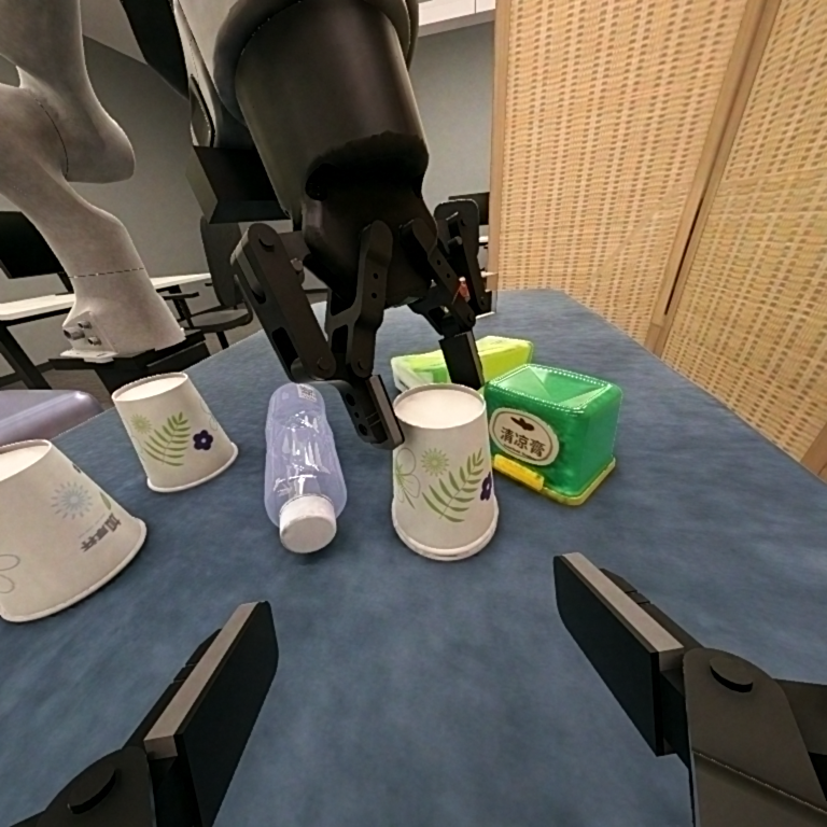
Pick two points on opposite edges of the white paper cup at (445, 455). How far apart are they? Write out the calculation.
Physical size: about 10.6 cm
Edges: (445, 383), (445, 555)
Size in pixels = 555 - 383 = 172 px
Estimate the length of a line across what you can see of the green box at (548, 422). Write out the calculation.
Physical size: about 8.5 cm
Edges: (538, 474), (559, 369)
Size in pixels = sqrt((559 - 538)^2 + (474 - 369)^2) = 107 px
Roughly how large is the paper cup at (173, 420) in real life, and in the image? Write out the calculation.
Physical size: about 10.6 cm
Edges: (155, 375), (200, 484)
Size in pixels = sqrt((200 - 155)^2 + (484 - 375)^2) = 118 px
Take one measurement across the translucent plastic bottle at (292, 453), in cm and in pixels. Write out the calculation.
Physical size: about 4.9 cm
Edges: (266, 458), (334, 447)
Size in pixels = sqrt((334 - 266)^2 + (458 - 447)^2) = 69 px
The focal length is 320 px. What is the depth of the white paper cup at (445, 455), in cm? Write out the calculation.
Depth = focal length * physical size / size in pixels = 320 * 10.6 / 172 = 19.7 cm
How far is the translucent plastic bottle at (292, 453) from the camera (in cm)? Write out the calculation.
Depth = focal length * physical size / size in pixels = 320 * 4.9 / 69 = 22.7 cm
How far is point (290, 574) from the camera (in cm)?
19.6
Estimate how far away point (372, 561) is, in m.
0.199
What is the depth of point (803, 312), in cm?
54.6
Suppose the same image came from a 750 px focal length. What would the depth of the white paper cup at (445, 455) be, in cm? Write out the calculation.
Depth = focal length * physical size / size in pixels = 750 * 10.6 / 172 = 46.2 cm
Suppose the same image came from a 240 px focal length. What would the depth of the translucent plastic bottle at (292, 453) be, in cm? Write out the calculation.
Depth = focal length * physical size / size in pixels = 240 * 4.9 / 69 = 17.0 cm
